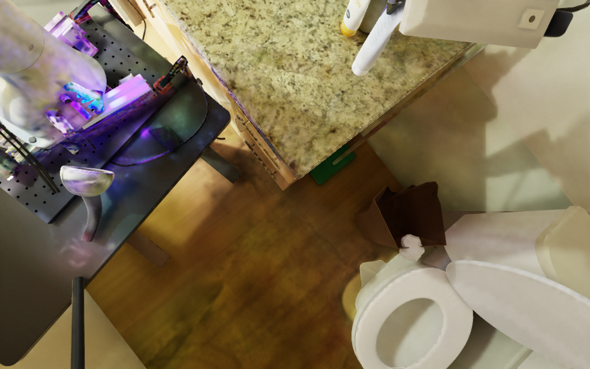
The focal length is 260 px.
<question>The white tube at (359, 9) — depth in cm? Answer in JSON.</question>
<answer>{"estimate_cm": 50.0}</answer>
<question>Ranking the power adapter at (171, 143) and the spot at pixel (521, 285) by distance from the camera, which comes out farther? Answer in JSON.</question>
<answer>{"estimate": "spot at pixel (521, 285)"}</answer>
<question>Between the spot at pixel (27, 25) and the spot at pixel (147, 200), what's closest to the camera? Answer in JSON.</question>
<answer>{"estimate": "spot at pixel (27, 25)"}</answer>
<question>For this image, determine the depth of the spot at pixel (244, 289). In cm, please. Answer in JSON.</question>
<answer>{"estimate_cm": 132.4}</answer>
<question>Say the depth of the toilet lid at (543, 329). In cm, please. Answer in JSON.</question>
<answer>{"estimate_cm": 77.3}</answer>
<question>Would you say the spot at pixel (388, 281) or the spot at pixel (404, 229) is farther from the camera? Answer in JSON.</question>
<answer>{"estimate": "spot at pixel (404, 229)"}</answer>
